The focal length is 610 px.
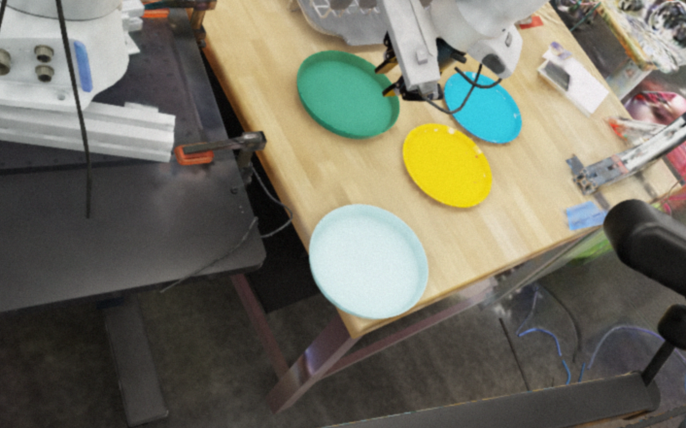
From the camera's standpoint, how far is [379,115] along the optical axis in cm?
107.1

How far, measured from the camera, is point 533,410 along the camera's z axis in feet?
1.077

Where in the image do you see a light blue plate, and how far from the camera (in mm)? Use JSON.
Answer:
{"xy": [385, 282], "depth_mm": 899}

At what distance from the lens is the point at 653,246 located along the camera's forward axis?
30.5 centimetres

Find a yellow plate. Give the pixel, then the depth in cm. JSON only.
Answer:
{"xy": [459, 164], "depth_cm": 107.5}

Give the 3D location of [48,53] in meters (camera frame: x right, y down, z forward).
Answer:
(-0.296, -0.165, 0.683)

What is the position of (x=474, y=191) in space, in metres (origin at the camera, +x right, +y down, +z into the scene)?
(0.237, -0.039, 1.054)

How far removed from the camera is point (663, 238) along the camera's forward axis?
0.990ft

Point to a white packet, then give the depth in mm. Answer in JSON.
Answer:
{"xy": [584, 89], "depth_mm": 1318}

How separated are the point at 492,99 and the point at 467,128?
11.9 cm

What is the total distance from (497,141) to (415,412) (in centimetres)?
90.7

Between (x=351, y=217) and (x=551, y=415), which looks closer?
(x=551, y=415)

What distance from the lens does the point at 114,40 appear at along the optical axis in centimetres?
73.9

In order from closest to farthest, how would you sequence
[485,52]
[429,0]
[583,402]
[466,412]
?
[466,412] < [583,402] < [485,52] < [429,0]

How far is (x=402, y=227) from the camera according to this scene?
94.7cm

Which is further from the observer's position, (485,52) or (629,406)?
(485,52)

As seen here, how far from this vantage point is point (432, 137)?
1088 millimetres

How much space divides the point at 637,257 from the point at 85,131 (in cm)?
56.0

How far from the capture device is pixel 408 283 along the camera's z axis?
91.2 cm

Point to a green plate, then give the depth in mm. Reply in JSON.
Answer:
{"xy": [331, 98], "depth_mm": 1052}

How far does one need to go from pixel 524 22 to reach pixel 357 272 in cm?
82.6
